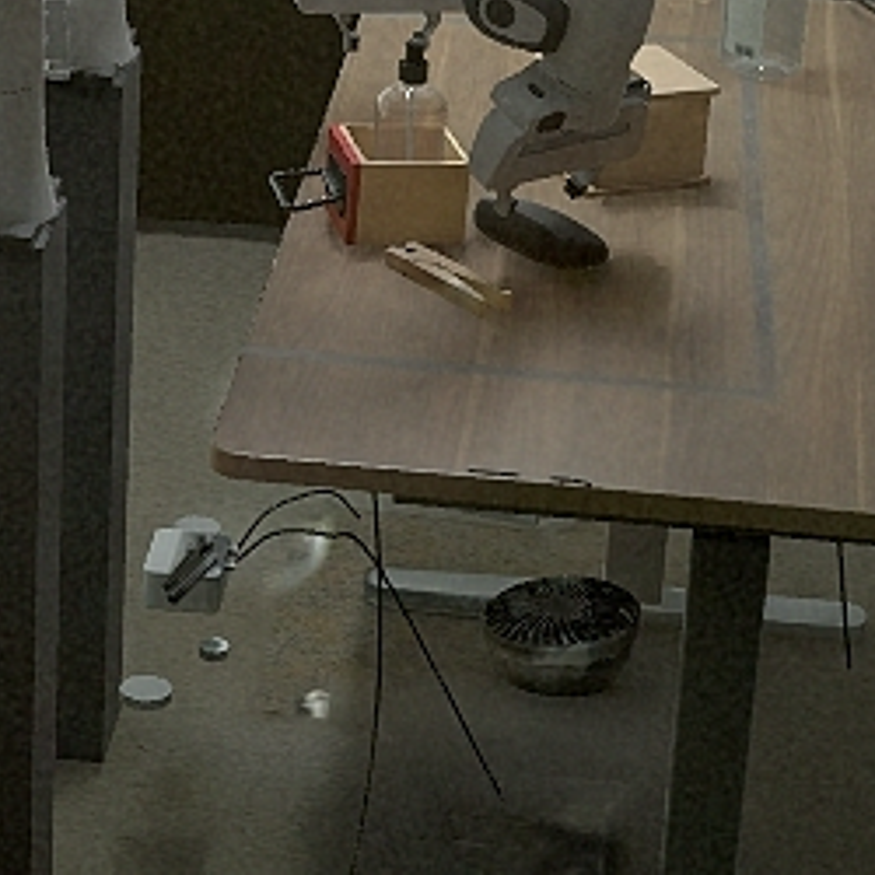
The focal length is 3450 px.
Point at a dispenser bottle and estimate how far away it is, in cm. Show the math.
Position in the image: (397, 106)
Edge pixels: (408, 160), (412, 84)
Span in pixels = sqrt((412 - 408)^2 + (160 - 84)^2) = 76 px
Real span ≈ 7.6 cm
Distance = focal length * real span / span in pixels = 3450 * 7.6 / 76 = 345.0 cm
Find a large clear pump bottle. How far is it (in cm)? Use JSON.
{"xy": [768, 8], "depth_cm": 394.6}
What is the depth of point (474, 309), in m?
3.29
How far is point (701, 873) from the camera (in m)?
3.09
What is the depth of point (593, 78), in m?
3.31
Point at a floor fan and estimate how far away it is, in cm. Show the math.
Position in the image: (519, 642)
Edge pixels: (483, 637), (636, 637)
Span in pixels = 636 - 483 = 153 px
Real span ≈ 19.4 cm
Distance = focal length * real span / span in pixels = 3450 * 19.4 / 153 = 437.5 cm
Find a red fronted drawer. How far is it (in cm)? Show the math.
Position in the image: (369, 208)
Edge pixels: (270, 185), (468, 185)
Span in pixels = 468 - 270 = 198 px
Real span ≈ 20.2 cm
Distance = focal length * real span / span in pixels = 3450 * 20.2 / 198 = 352.0 cm
